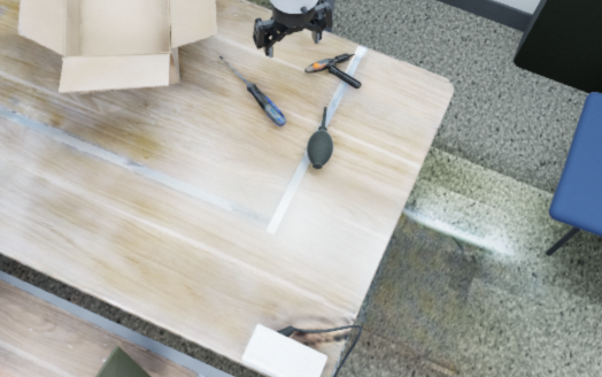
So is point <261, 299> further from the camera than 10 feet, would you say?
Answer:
Nope.
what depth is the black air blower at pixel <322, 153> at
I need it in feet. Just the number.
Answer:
5
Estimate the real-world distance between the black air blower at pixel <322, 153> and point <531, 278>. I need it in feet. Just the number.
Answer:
4
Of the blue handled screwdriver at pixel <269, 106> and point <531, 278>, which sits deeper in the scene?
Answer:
point <531, 278>
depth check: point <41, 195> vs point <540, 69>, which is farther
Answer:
point <540, 69>
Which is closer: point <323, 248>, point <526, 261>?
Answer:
point <323, 248>
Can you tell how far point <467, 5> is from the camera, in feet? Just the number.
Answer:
9
